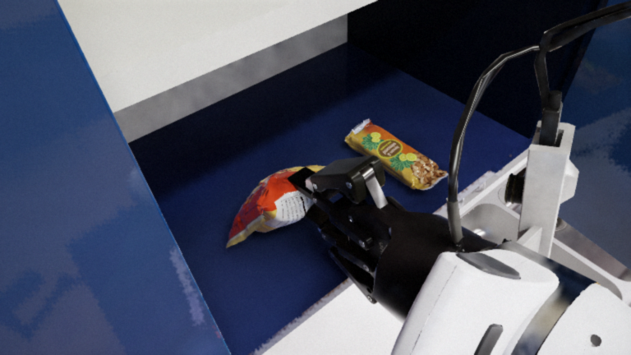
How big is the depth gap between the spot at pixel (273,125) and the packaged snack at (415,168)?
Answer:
10.1 centimetres
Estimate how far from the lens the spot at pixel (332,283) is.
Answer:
39.0 centimetres
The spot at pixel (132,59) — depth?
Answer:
19.0 centimetres
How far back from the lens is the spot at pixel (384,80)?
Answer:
61.6 centimetres
